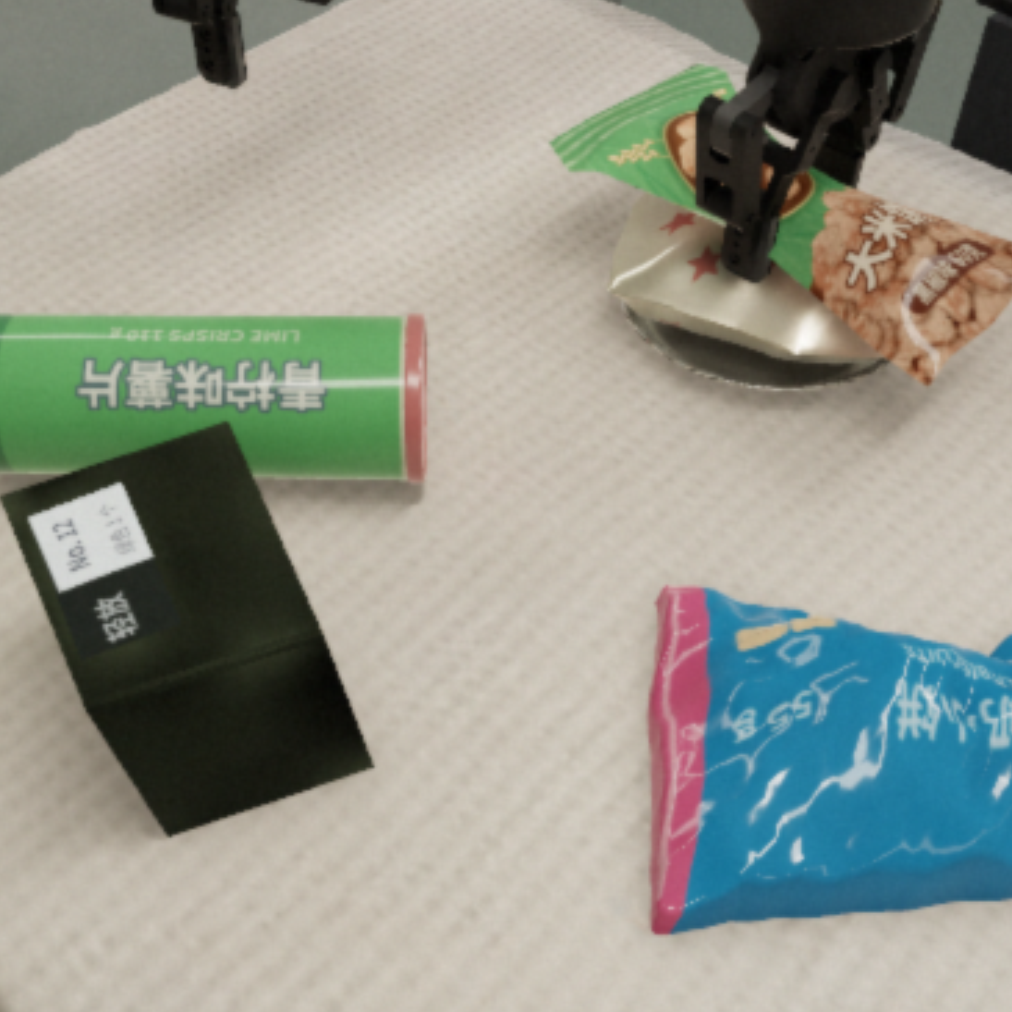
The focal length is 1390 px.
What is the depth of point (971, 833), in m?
0.45
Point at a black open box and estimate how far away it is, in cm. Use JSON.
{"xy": [148, 575], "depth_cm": 47.0}
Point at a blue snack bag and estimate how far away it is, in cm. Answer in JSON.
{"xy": [791, 822], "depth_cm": 45.9}
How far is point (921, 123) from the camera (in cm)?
195.2
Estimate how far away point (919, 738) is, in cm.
46.1
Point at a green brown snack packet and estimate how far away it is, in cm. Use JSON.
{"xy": [949, 275], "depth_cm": 58.4}
